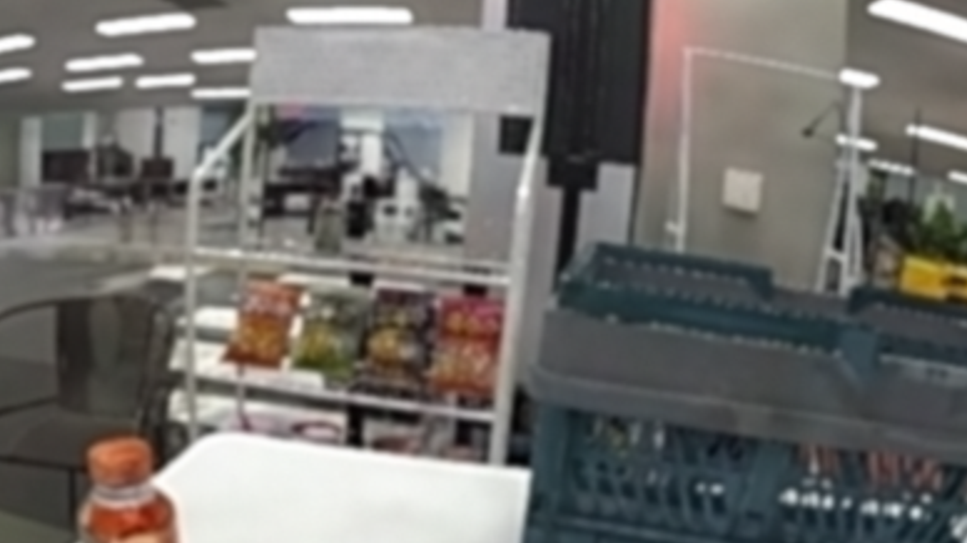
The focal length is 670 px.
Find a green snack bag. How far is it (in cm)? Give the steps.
Position in the image: (342, 322)
Edge pixels: (320, 373), (340, 284)
Size in the image = √((340 − 320)² + (373 − 284)²) = 91 px
True size ≈ 21.7 cm
Depth = focal length × true size / size in the image = 670 × 21.7 / 91 = 159.8 cm
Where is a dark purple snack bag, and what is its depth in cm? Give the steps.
Position in the image: (397, 310)
Edge pixels: (390, 383), (406, 289)
Size in the image = √((406 − 390)² + (383 − 289)²) = 95 px
True size ≈ 22.2 cm
Depth = focal length × true size / size in the image = 670 × 22.2 / 95 = 156.6 cm
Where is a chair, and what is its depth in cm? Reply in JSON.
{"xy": [61, 439], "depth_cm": 159.7}
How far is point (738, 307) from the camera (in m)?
0.313
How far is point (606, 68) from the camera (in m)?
1.380
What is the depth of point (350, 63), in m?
1.435
